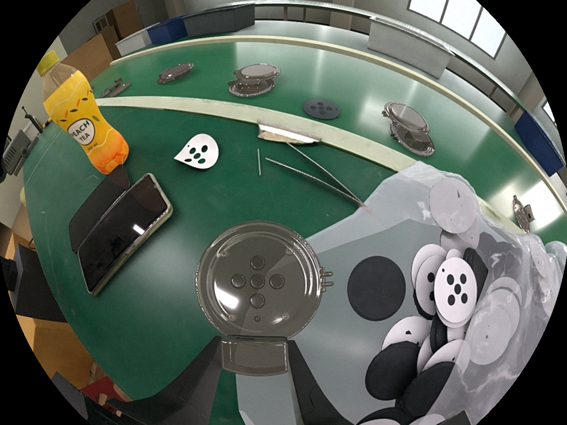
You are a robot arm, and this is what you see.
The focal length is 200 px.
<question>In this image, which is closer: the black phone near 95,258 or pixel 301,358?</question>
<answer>Pixel 301,358 sits closer.</answer>
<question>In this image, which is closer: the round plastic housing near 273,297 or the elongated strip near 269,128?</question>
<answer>The round plastic housing sits closer.</answer>
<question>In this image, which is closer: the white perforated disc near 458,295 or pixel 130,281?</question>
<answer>The white perforated disc near 458,295 sits closer.</answer>
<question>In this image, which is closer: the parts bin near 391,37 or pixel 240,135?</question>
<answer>Pixel 240,135 sits closer.</answer>
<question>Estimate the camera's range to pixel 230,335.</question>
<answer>Approximately 11.2cm.</answer>
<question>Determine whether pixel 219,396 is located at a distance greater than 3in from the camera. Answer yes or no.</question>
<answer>yes</answer>
